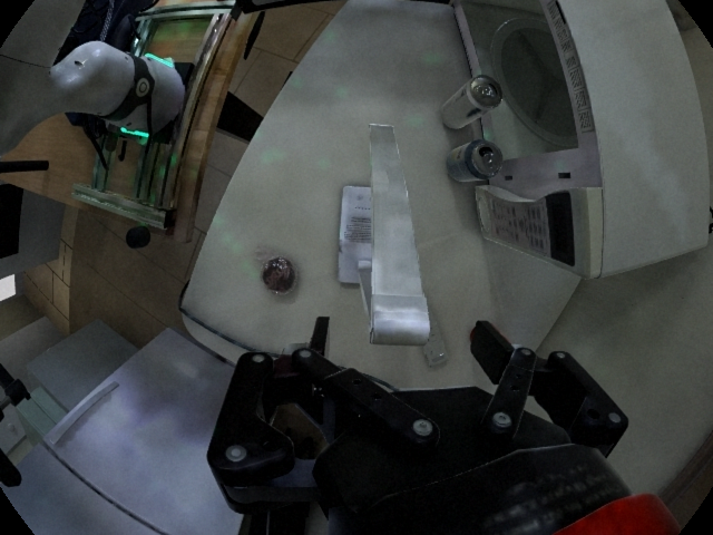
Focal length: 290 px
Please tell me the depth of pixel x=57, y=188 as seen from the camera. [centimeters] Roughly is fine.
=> 49
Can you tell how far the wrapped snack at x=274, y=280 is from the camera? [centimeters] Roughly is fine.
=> 52
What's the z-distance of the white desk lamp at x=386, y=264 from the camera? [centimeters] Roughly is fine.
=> 20
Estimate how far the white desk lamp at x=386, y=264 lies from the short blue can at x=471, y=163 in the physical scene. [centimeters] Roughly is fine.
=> 30
